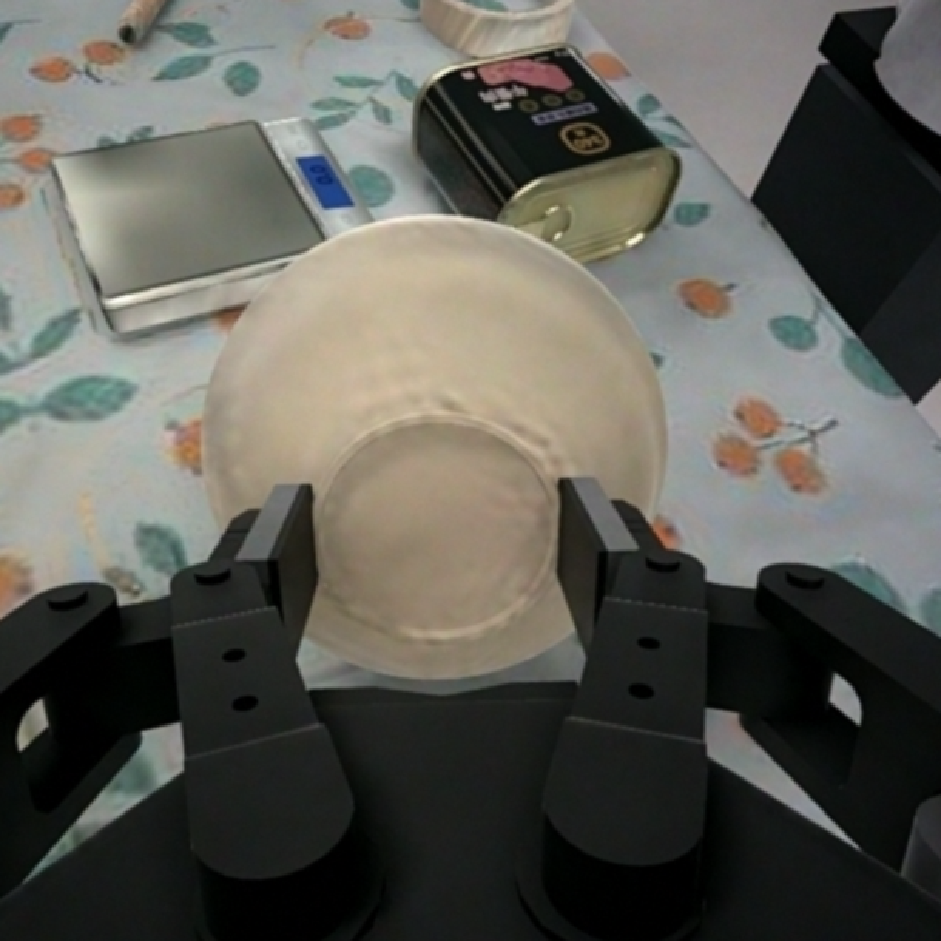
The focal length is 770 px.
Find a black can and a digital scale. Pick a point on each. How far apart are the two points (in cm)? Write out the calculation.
Black can: at (590, 150), depth ~ 32.5 cm
Digital scale: at (145, 222), depth ~ 33.4 cm
Difference across the image ~ 19.4 cm
Depth difference = 33.4 - 32.5 = 0.9 cm
Straight-line distance = sqrt(difference across the image**2 + depth difference**2) = sqrt(19.4**2 + 0.9**2) = 19.4 cm
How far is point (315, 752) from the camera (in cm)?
6.4
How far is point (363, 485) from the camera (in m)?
0.153
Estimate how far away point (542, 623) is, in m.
0.172
